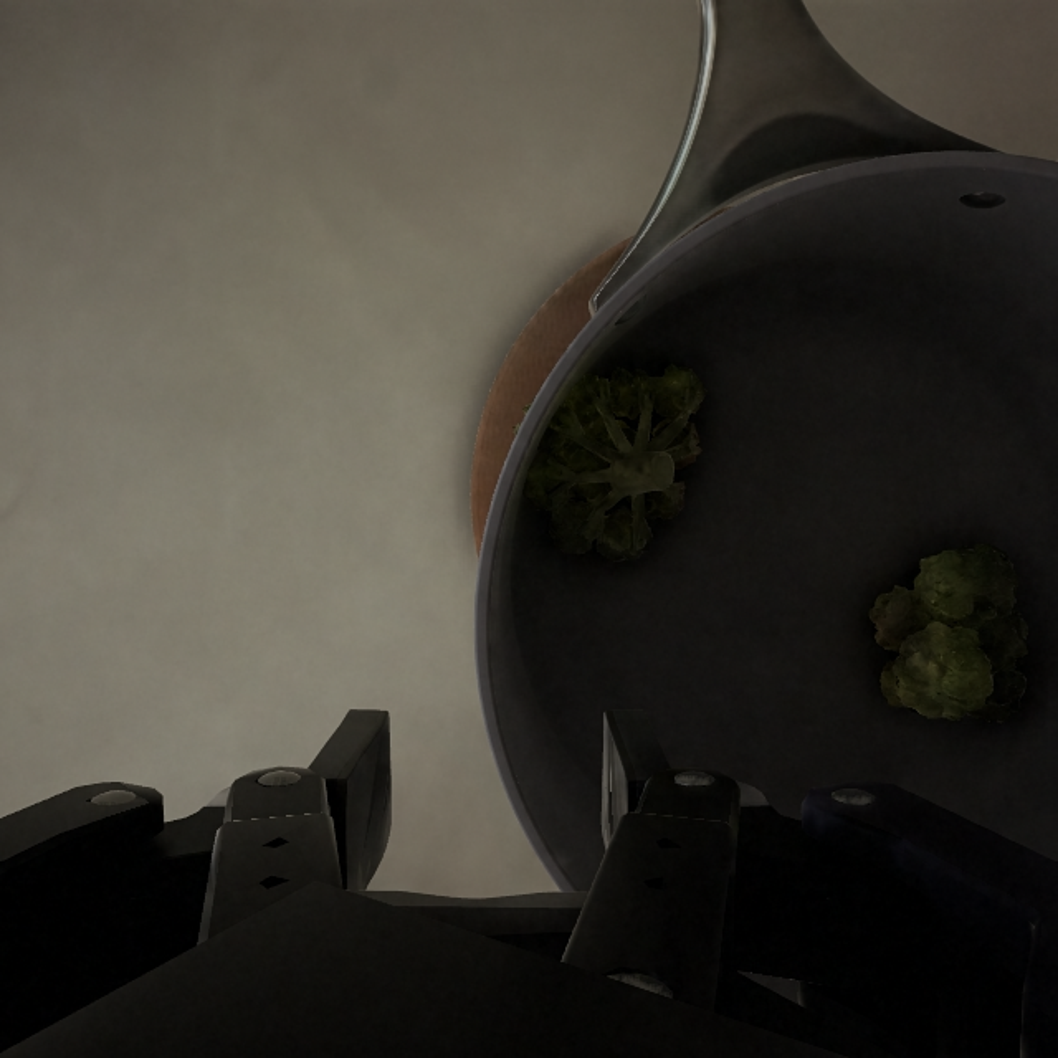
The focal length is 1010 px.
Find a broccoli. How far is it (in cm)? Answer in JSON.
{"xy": [607, 471], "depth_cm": 29.5}
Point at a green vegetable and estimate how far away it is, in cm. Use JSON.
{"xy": [906, 620], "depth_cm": 30.5}
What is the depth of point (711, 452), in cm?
31.8
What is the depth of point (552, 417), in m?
0.293
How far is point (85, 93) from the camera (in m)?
0.324
